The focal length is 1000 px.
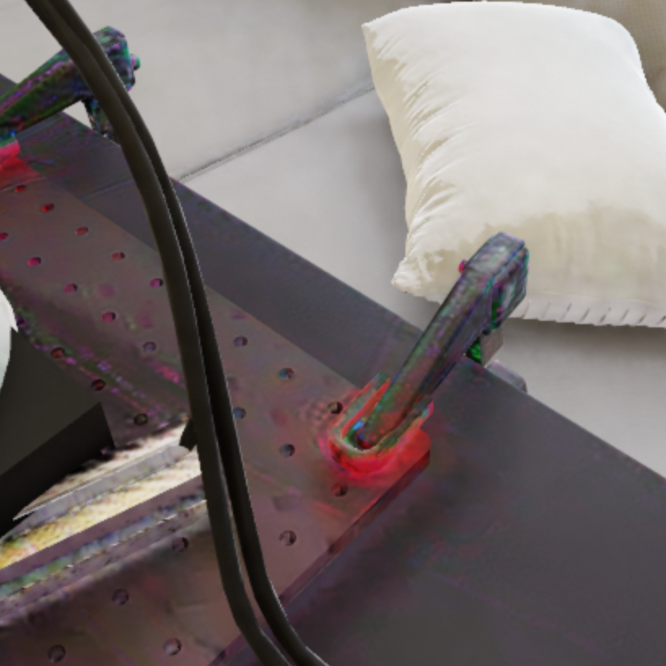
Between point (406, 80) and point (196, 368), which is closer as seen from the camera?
point (196, 368)

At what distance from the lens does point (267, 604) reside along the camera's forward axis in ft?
0.84

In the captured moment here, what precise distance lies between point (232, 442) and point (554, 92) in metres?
0.67

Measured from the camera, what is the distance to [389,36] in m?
0.99

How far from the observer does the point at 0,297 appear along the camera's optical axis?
0.34 m

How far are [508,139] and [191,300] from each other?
617mm

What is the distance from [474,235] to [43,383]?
488 millimetres

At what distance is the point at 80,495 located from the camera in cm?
32.2

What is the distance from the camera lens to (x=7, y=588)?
314mm

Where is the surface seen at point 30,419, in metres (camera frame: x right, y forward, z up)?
(-0.094, 0.310, -0.027)

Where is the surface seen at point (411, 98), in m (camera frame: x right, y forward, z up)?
(0.071, 0.911, 0.212)

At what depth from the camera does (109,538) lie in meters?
0.32

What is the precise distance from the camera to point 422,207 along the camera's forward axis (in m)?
0.81

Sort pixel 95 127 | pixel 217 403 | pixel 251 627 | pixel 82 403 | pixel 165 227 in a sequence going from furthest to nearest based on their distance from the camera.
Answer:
pixel 95 127, pixel 82 403, pixel 251 627, pixel 217 403, pixel 165 227

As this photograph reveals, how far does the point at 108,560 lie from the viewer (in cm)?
32.3

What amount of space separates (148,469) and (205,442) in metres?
0.11

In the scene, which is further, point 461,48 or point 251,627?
point 461,48

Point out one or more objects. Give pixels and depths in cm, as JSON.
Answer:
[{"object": "white pillow", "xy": [619, 179], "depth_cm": 75.7}, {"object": "bar clamp", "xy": [482, 300], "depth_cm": 36.6}]
